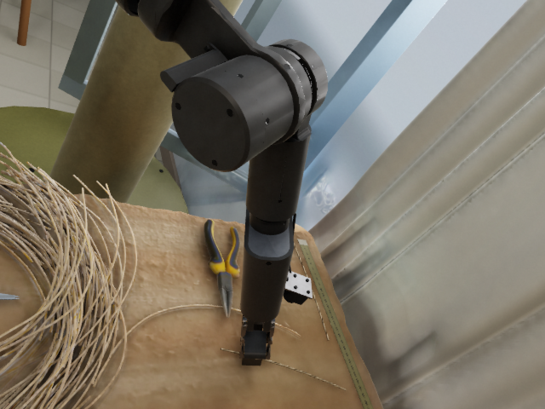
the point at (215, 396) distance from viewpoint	48.7 cm
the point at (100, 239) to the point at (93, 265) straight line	5.5 cm
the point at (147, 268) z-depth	55.0 cm
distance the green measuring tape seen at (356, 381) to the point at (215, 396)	22.4 cm
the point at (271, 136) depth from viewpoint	27.0 cm
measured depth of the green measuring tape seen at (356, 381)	61.5 cm
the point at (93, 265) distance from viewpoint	49.3 cm
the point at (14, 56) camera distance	178.0 cm
